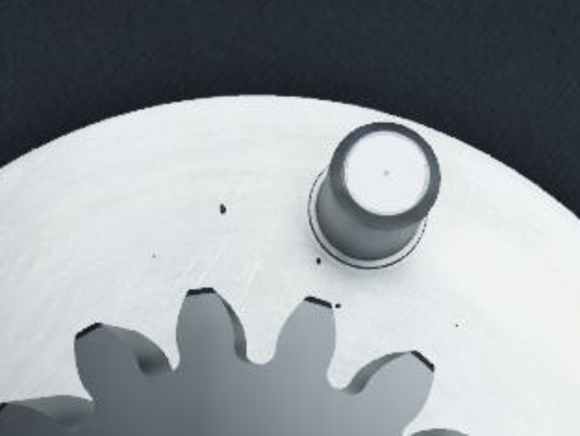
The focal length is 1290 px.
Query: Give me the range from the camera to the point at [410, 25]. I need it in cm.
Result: The point at [410, 25] is at a depth of 20.1 centimetres.
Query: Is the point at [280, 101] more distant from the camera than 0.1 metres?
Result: yes
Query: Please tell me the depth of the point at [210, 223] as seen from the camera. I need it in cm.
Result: Measured from the camera, the point at [210, 223] is 18.6 centimetres away.
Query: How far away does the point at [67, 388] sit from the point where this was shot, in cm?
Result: Looking through the camera, the point at [67, 388] is about 18.1 centimetres away.
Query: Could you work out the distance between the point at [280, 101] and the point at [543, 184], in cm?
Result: In the real scene, the point at [280, 101] and the point at [543, 184] are separated by 4.3 centimetres, point to point.
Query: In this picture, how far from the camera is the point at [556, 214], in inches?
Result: The z-distance from the camera to the point at [556, 214] is 7.4 inches.
